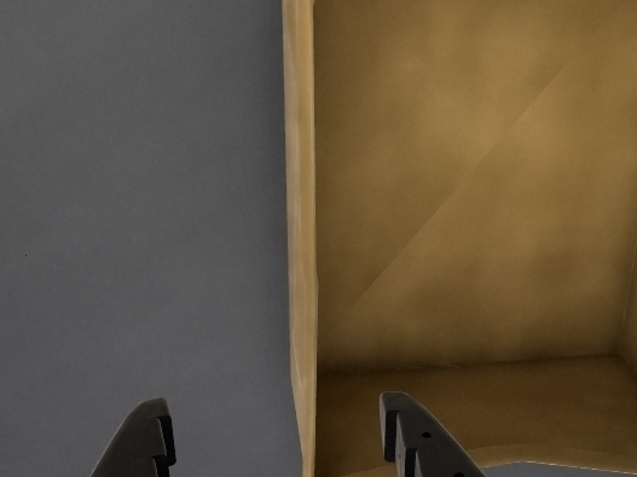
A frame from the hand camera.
distance from the point at column 485, row 117 to the point at column 412, row 221 (inches) ... 1.3
the brown box located at column 498, row 151 distance to camera (inches) ... 8.1
dist the brown box located at column 498, row 151 to the point at column 455, row 365 (inches) ... 2.7
